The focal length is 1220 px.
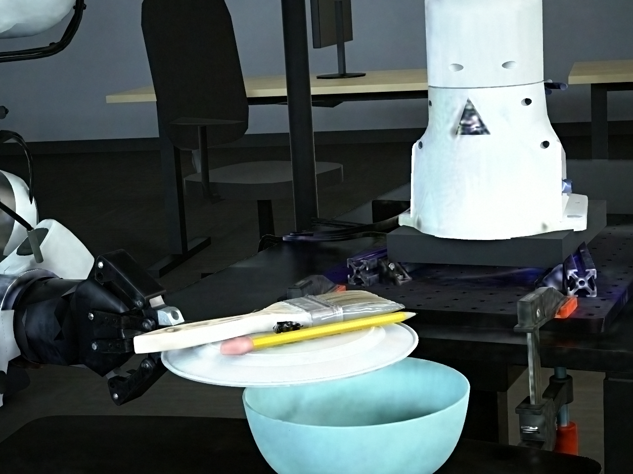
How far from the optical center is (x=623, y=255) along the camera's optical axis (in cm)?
122.9

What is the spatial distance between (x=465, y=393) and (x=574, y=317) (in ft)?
0.568

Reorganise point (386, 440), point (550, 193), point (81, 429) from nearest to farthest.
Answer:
point (386, 440)
point (81, 429)
point (550, 193)

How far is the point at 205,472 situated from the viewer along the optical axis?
0.948 meters

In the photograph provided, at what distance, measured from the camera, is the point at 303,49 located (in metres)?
1.568

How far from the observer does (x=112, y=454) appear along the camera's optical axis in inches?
39.38

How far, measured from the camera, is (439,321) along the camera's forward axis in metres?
1.066

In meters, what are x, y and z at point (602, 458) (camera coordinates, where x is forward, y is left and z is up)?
(2.732, -0.642, -0.498)

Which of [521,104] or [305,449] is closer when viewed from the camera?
[305,449]

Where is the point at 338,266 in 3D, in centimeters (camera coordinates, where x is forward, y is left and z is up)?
(125.3, -2.2, -3.1)

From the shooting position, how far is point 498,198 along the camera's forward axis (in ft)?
3.679

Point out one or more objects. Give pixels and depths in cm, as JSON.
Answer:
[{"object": "paint brush", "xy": [332, 301], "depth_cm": 92.7}, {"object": "yellow pencil", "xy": [243, 348], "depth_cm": 84.1}]

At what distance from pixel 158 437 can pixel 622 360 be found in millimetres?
390

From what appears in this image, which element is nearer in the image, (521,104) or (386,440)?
(386,440)

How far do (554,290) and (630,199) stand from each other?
0.627 meters

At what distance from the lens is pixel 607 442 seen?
1902 millimetres

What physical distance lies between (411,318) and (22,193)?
37.2 cm

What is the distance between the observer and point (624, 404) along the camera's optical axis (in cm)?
187.7
